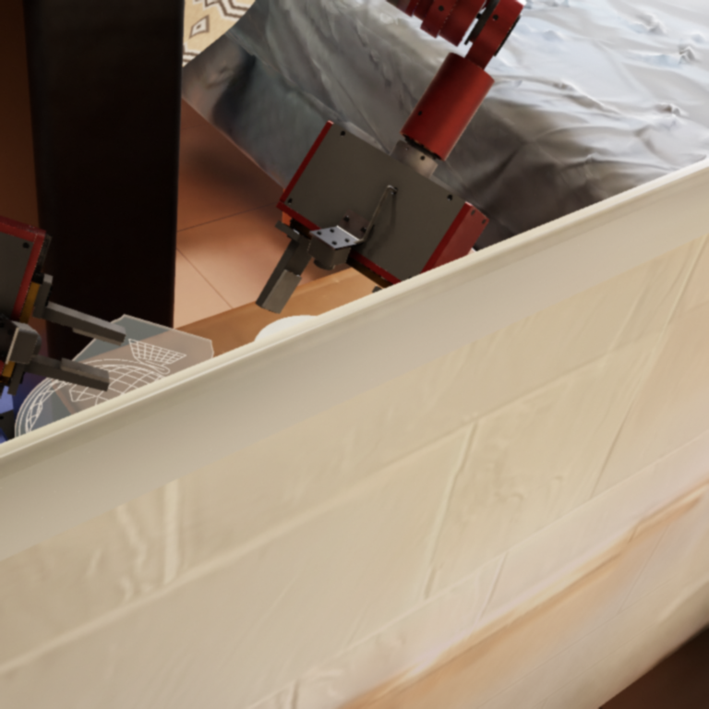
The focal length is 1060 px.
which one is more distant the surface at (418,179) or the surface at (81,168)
The surface at (81,168) is farther.
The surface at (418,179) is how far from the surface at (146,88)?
approx 38.6 centimeters
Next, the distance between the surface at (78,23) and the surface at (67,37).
Somewhere around 1.6 centimeters.
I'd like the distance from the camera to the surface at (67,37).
Looks like 98.1 centimeters.
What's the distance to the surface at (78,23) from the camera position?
The camera is 97.8 centimeters from the surface at (78,23).
